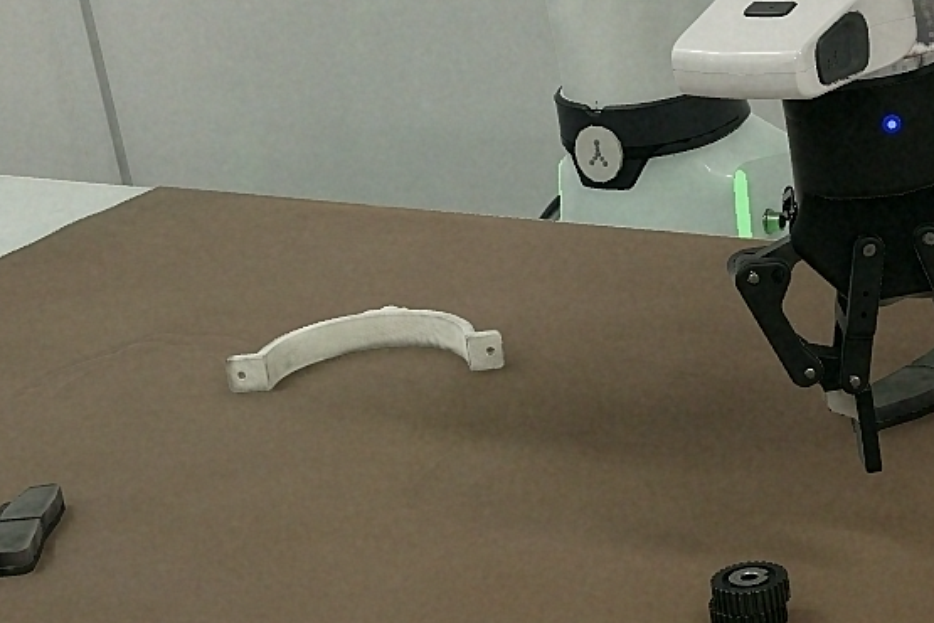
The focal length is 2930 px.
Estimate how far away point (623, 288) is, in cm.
170.1
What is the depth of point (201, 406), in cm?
163.3
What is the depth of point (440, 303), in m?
1.734
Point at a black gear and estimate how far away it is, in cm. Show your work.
Position in the image: (744, 595)
Edge pixels: (712, 593), (788, 582)
Size in pixels = √((788 - 712)² + (593 - 582)²) = 77 px
True size ≈ 3.2 cm
Distance = focal length · true size / size in pixels = 2930 · 3.2 / 77 = 121.8 cm
